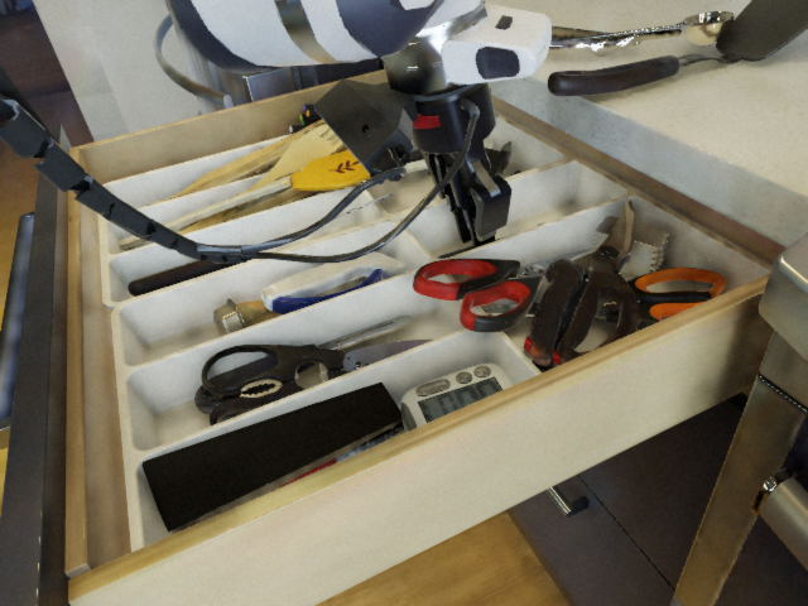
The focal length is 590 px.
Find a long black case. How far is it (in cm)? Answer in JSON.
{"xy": [231, 470], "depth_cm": 40.1}
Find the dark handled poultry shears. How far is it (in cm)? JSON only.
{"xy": [549, 325], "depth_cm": 42.5}
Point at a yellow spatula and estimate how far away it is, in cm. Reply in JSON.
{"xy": [314, 176], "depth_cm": 66.8}
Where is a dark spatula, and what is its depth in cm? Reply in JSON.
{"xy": [758, 35], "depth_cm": 53.1}
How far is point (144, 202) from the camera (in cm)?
76.0
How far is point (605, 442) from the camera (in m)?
0.409
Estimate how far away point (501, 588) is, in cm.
107.6
